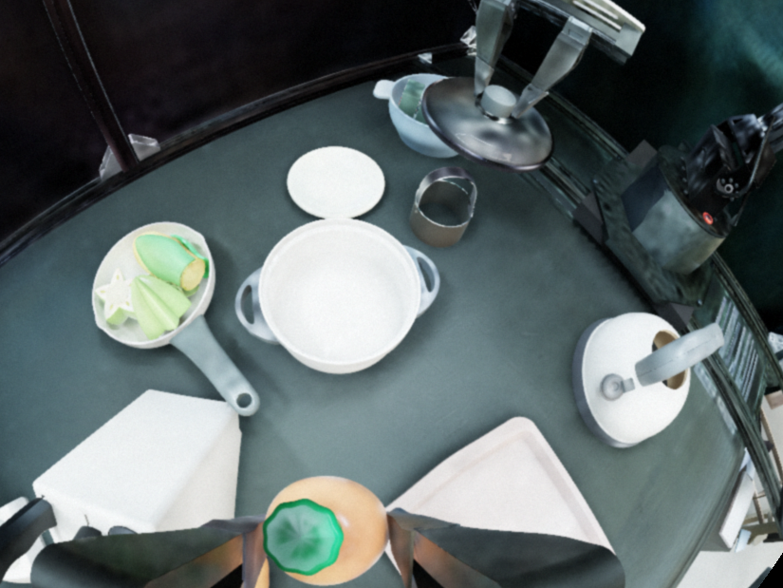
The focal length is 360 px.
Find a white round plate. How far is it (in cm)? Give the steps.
Location: (320, 174)
Endpoints: (287, 182), (384, 182)
Apparent size = 384 − 287 = 97 px
Real size ≈ 9.8 cm
Distance from the camera = focal length × real size ÷ apparent size = 360 × 9.8 ÷ 97 = 36.4 cm
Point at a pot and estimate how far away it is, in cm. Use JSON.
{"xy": [320, 303], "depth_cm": 30.3}
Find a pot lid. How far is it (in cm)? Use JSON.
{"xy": [522, 143], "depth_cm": 23.3}
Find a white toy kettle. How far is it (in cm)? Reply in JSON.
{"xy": [609, 355], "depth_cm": 23.8}
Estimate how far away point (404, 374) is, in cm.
27.7
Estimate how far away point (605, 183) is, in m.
0.336
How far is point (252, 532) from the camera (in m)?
0.077
